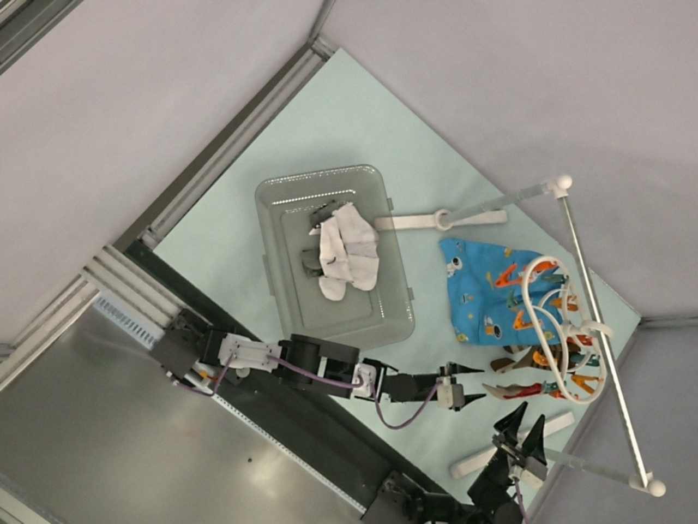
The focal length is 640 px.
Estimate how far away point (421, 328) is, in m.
1.576
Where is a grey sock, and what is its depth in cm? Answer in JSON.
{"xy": [307, 261], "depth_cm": 146.7}
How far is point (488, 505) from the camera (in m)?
1.135
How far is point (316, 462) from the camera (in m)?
1.457
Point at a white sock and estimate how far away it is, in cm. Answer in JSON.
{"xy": [328, 237], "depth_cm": 147.4}
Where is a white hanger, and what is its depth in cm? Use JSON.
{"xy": [581, 332], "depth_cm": 119.6}
